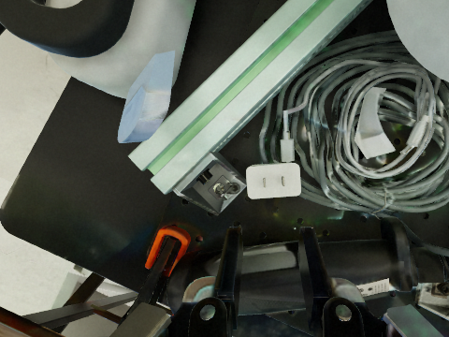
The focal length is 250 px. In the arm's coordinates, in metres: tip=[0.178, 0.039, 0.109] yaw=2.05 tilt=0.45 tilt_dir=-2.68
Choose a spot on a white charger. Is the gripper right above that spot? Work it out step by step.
White charger: pixel (289, 177)
Going straight down, the gripper lands at: (265, 203)
Offset right in the image ~ 0.016 m
Offset up in the image ~ 0.028 m
Image right, in the arm's axes = (cos(yaw), sin(yaw)) = (cos(2.05), sin(2.05)) = (-0.461, 0.887)
Image up, in the arm's axes = (-sin(yaw), cos(yaw)) = (-0.887, -0.461)
Move = offset right * image right + offset up * image up = 0.016 * (-0.461, 0.887) + 0.028 * (-0.887, -0.461) = (-0.032, 0.001) m
Target = tip + move = (0.178, 0.039) + (-0.032, 0.001) = (0.146, 0.040) m
Length of the move = sqrt((-0.032)**2 + 0.001**2) = 0.032 m
Lined up (within 0.02 m)? 0.032 >= 0.02, so no
